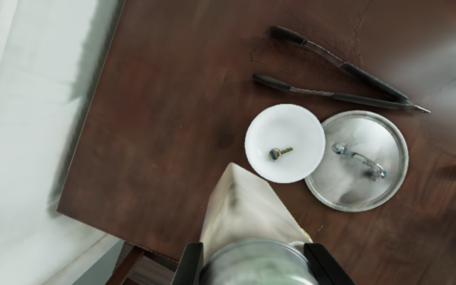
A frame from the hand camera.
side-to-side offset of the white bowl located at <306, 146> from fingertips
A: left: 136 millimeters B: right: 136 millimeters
B: right: 136 millimeters

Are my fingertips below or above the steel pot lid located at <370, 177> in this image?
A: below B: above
A: below

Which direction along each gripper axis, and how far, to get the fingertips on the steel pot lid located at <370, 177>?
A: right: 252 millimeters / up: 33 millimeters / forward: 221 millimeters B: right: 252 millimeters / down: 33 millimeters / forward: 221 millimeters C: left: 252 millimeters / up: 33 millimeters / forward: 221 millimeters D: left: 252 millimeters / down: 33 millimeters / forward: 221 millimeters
B: right: 252 millimeters / down: 33 millimeters / forward: 221 millimeters

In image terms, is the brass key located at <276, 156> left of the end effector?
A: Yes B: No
B: No

